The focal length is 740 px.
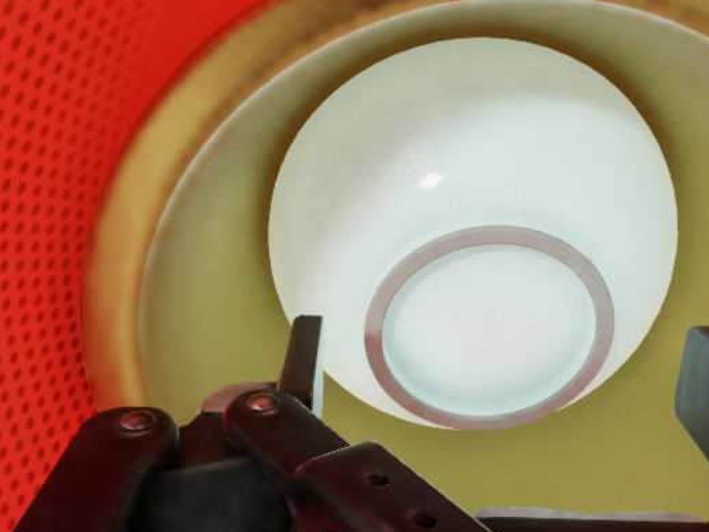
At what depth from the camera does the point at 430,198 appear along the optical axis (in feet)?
0.59

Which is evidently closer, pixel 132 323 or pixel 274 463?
pixel 274 463

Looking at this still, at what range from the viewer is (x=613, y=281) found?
0.623 ft

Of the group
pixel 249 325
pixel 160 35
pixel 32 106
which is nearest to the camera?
pixel 32 106

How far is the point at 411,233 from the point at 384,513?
0.11 meters

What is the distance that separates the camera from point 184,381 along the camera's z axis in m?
0.21

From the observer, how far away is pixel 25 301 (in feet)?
0.54

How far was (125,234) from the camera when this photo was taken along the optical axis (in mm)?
161

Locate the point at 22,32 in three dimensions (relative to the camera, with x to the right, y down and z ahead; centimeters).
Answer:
(-5.6, -3.9, 12.7)

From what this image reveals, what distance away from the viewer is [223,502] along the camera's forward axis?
112mm

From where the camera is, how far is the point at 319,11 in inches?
5.46

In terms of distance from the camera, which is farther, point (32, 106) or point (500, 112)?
point (500, 112)

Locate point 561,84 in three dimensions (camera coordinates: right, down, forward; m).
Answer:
(0.053, -0.047, 0.190)

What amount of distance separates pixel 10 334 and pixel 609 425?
0.608ft

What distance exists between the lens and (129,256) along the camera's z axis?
0.16 meters

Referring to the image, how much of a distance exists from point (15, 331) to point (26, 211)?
1.07 inches

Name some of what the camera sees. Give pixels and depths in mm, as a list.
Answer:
- white bowl (491, 304): 192 mm

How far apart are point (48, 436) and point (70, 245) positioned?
0.150 feet
